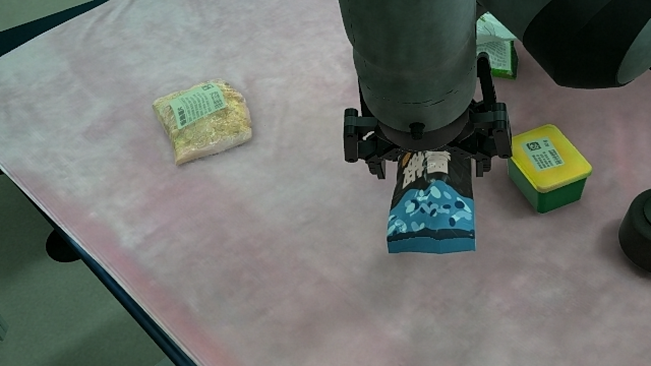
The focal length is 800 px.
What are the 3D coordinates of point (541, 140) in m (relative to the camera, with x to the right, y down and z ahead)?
(0.257, -0.050, 0.948)

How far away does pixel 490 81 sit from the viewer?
0.817 meters

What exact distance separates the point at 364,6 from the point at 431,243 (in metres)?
0.358

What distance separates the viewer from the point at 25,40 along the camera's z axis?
2077 mm

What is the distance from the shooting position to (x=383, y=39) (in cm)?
48.8

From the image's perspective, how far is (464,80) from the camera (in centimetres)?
55.6

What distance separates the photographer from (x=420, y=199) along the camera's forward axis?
2.617 feet

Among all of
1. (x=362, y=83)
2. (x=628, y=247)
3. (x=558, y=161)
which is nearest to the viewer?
(x=362, y=83)

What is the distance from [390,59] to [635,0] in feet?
0.483

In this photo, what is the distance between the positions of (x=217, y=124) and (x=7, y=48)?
1213mm

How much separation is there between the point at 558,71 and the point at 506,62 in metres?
0.651

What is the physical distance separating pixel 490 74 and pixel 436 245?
0.186 meters

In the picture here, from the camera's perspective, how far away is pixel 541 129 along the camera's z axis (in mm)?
961

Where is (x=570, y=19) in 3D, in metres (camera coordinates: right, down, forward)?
(0.142, -0.095, 0.462)

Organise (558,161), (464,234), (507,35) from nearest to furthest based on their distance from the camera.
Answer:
(464,234) < (558,161) < (507,35)

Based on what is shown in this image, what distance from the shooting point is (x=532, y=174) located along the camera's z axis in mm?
913

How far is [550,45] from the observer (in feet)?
1.568

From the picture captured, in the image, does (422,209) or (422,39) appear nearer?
(422,39)

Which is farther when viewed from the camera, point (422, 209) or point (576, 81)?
point (422, 209)

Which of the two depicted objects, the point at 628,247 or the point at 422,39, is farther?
the point at 628,247

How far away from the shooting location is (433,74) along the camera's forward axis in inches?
20.91

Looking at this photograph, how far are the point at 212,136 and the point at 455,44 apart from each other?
625 millimetres

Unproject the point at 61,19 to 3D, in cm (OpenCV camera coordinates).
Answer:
(-70.2, -43.4, 212.2)
